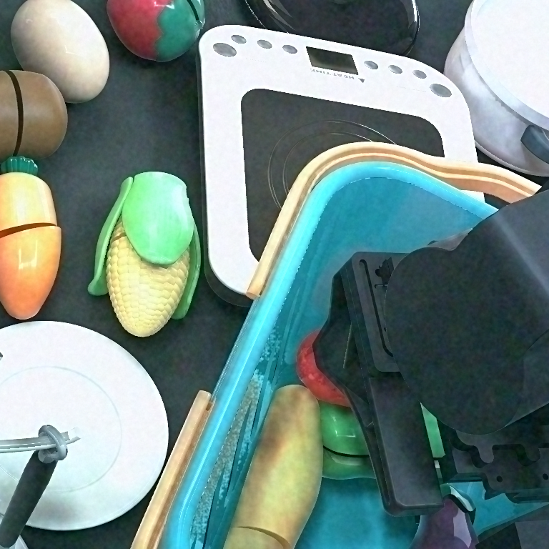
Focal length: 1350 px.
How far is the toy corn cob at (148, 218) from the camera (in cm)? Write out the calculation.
Real size ≈ 3.4 cm
Opposite edges: (122, 218), (193, 218)
Size in pixels = 193 - 122 = 71 px
Depth = focal length × real size / size in pixels = 1350 × 3.4 / 71 = 64.6 cm
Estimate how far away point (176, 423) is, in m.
0.617
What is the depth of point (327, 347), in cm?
57.5
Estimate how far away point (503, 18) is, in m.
0.806
